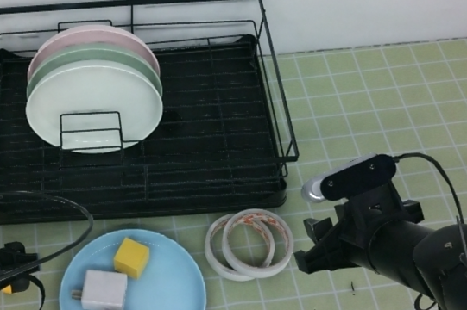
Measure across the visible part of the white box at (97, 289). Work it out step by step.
Actual span ≈ 5.4 cm
Opposite edges: (82, 288), (126, 293)
Apparent span = √((126 - 82)² + (293 - 288)²) = 44 px
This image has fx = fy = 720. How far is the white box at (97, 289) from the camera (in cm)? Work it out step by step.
Depth = focal length · actual span / apparent span = 720 · 5.4 / 44 = 88.4 cm
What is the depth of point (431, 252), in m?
0.587
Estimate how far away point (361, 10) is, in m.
1.122
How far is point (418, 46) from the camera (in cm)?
115.3
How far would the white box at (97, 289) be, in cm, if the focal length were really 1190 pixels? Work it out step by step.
Depth = focal length · actual span / apparent span = 1190 · 5.4 / 44 = 146.0 cm
